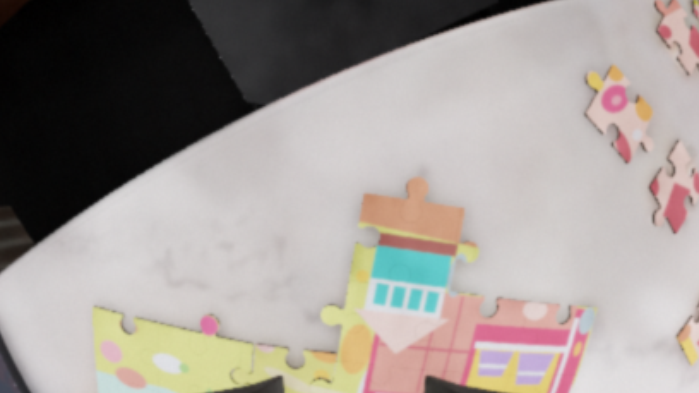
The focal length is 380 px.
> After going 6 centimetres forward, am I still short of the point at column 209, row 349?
no
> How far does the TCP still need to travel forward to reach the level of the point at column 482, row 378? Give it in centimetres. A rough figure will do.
3 centimetres
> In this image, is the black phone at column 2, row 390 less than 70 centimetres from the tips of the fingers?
yes
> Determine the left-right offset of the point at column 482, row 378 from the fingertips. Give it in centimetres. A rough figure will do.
right: 8 centimetres
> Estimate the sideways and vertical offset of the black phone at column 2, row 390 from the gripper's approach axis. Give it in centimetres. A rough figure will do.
left: 29 centimetres and down: 6 centimetres
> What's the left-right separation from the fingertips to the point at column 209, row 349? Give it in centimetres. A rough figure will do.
left: 8 centimetres
